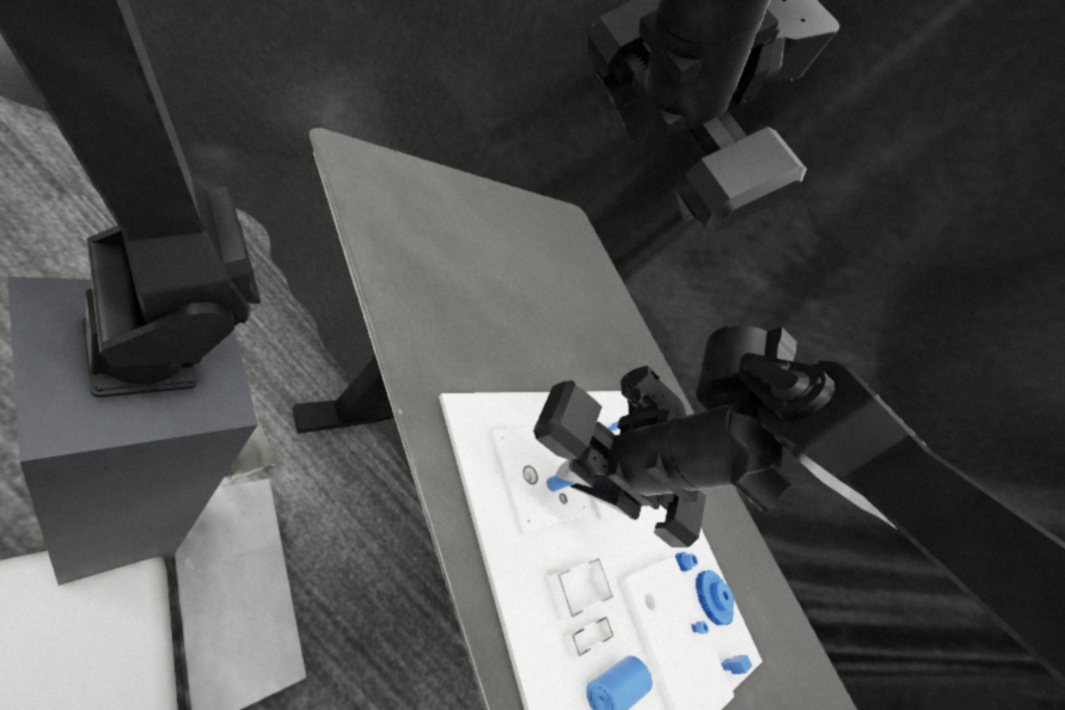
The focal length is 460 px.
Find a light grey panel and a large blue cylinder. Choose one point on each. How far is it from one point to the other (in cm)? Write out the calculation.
Light grey panel: at (242, 648), depth ≈ 85.1 cm
Large blue cylinder: at (610, 687), depth ≈ 40.4 cm
Difference in the image plane ≈ 60.0 cm
Depth difference = 85.1 - 40.4 = 44.7 cm
Distance = sqrt(difference in the image plane^2 + depth difference^2) = sqrt(60.0^2 + 44.7^2) = 74.8 cm
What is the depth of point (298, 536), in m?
1.050
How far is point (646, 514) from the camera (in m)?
0.598
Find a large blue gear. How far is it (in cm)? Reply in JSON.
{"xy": [709, 589], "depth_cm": 58.2}
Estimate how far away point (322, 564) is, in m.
1.049
